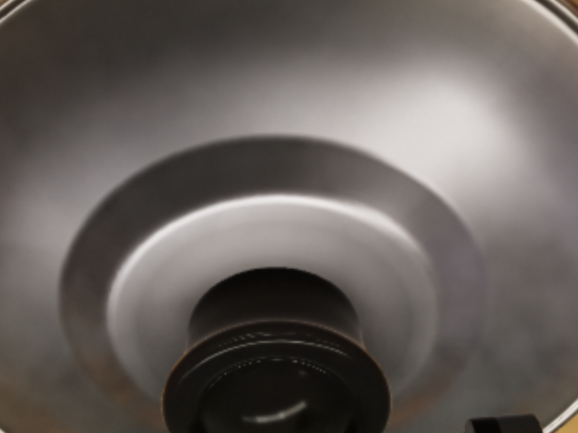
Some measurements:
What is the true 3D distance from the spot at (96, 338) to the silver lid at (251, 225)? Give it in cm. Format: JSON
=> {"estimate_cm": 2.6}
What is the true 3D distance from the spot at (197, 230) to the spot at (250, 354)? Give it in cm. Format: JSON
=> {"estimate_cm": 1.6}
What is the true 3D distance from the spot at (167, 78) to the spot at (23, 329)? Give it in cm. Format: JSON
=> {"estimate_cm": 4.0}
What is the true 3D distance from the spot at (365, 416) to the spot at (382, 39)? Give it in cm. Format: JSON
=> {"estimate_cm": 4.0}
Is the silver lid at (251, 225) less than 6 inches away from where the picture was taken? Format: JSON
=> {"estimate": true}
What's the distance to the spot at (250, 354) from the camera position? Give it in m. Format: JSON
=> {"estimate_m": 0.105}
